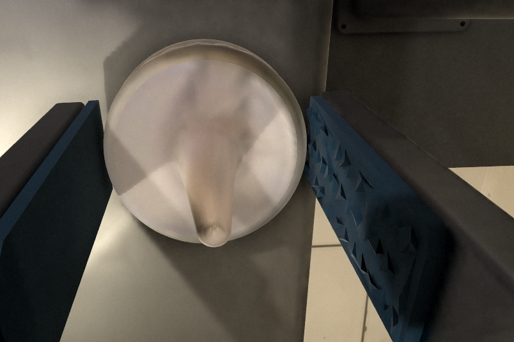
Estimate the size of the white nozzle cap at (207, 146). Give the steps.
Real size ≈ 4.1 cm
Edges: (132, 71), (276, 214)
Size in the image = sqrt((276 - 132)^2 + (214 - 71)^2) = 203 px
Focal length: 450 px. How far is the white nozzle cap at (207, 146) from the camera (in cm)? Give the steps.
Depth = focal length * real size / size in the image = 450 * 4.1 / 203 = 9.1 cm
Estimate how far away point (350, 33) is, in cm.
59.9
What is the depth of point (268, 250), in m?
0.124
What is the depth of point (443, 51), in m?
0.614
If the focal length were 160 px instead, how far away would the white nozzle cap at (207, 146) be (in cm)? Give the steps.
Depth = focal length * real size / size in the image = 160 * 4.1 / 203 = 3.2 cm
